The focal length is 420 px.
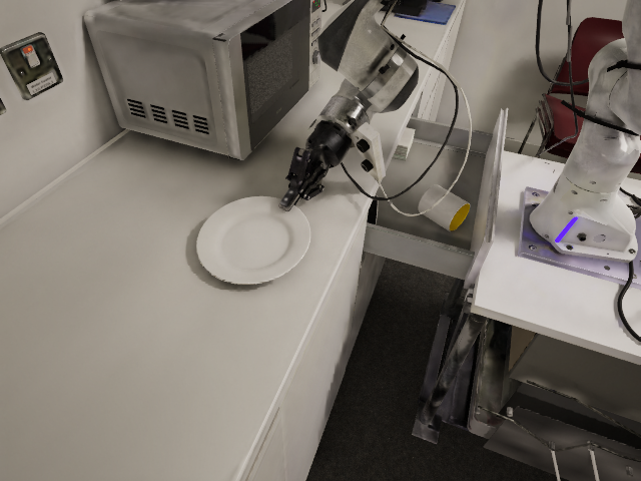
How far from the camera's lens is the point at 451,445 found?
4.461 ft

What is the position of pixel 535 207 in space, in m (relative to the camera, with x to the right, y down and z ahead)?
(0.524, -0.079, 1.026)

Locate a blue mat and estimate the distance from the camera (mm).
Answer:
(441, 9), 1668 mm

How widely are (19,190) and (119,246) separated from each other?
0.23 meters

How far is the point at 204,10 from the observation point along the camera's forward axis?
791mm

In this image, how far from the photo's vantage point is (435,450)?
1347 millimetres

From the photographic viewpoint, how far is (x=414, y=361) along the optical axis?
1569mm

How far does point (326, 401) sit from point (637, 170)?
1621mm

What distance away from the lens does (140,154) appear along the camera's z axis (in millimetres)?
892

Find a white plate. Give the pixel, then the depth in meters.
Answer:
(233,241), 0.708 meters

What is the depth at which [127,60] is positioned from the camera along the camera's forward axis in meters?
0.79

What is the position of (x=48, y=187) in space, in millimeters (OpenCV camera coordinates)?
(-518, -100, 801)

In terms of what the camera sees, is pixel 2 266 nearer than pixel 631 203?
Yes

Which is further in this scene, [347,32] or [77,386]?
[347,32]

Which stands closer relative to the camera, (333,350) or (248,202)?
(248,202)

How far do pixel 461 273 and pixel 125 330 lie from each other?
690 mm

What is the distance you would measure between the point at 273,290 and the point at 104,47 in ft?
1.88

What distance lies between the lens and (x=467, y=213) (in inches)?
41.27

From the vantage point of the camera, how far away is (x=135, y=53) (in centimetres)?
77.5
